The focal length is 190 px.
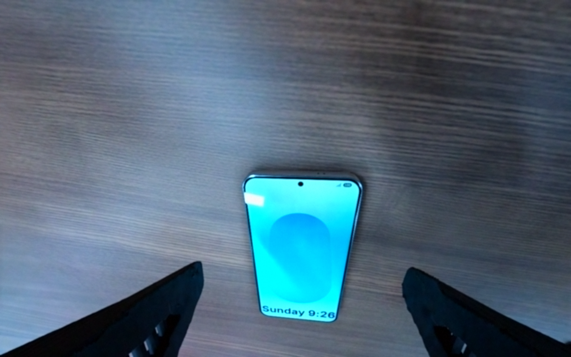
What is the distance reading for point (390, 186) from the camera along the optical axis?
0.376ft

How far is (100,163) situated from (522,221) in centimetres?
27.3

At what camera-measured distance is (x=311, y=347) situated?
0.698 feet

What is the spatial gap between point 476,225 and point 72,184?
274 millimetres

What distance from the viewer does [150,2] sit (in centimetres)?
8.2

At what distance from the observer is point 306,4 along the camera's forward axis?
79mm

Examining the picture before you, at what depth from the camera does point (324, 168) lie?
112 millimetres

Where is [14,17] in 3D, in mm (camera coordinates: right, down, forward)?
(-127, -75, 88)

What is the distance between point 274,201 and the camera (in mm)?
115

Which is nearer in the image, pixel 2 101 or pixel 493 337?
pixel 493 337

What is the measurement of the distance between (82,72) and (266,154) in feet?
0.34

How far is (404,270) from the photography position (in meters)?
0.15

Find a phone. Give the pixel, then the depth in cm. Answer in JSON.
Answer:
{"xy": [318, 222], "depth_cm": 11.9}

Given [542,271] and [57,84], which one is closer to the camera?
[57,84]

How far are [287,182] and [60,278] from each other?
0.823 ft

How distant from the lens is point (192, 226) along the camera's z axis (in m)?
0.14

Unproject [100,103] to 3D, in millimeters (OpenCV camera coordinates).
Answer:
(-102, -41, 103)

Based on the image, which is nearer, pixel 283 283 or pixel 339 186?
pixel 339 186
